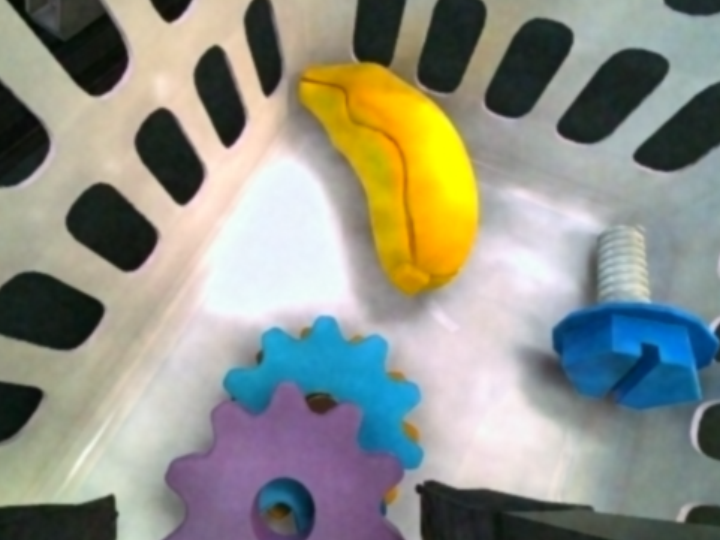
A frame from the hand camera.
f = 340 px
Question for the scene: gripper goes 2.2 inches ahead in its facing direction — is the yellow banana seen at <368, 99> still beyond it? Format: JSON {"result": false}
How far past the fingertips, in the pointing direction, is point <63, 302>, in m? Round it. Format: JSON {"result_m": 0.04}
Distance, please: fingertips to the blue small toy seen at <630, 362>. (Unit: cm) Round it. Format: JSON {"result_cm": 9}
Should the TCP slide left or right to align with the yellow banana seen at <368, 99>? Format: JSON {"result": "right"}
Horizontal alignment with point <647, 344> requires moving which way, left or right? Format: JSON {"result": "right"}
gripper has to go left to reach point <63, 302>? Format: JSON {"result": true}
